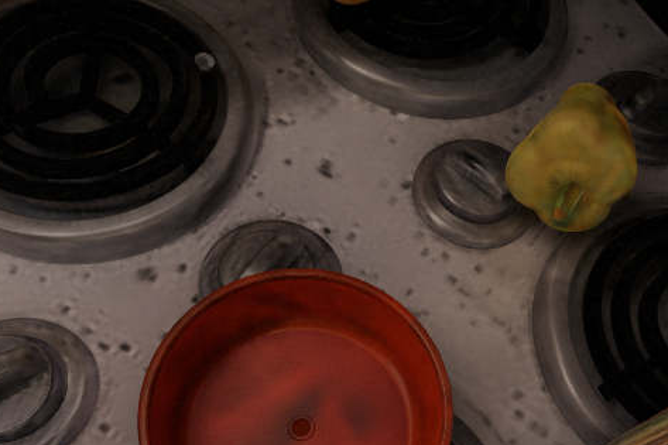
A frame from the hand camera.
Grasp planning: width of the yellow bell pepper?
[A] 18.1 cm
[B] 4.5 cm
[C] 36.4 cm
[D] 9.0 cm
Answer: B
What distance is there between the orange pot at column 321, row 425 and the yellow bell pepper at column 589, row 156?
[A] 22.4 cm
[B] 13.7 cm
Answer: B
